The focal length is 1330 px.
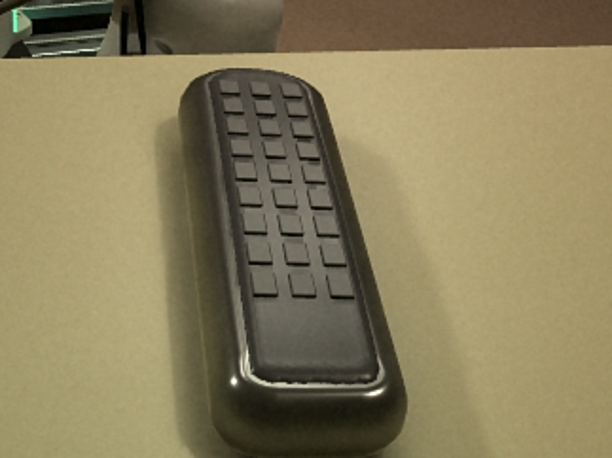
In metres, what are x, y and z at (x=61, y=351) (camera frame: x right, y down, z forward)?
(-0.058, 0.029, 0.319)

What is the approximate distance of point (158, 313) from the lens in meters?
0.335

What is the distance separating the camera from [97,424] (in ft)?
0.988

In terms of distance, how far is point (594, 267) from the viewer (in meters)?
0.378

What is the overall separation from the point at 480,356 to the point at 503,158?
100 mm

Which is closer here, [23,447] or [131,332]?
[23,447]

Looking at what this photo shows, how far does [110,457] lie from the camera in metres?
0.294

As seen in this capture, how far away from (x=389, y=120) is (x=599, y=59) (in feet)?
0.338

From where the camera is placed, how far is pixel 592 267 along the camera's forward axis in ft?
1.241

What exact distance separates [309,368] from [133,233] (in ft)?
0.282

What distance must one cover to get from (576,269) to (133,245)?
0.125m

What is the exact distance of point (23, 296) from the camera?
333mm

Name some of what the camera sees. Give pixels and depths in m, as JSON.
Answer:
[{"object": "dark grey remote", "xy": [292, 265], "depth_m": 0.321}]

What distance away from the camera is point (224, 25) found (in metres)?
0.790

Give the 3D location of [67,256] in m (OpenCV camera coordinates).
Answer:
(-0.062, 0.007, 0.349)

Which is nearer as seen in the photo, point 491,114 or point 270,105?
point 270,105

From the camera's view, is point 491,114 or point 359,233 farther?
point 491,114

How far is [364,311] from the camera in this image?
313 millimetres
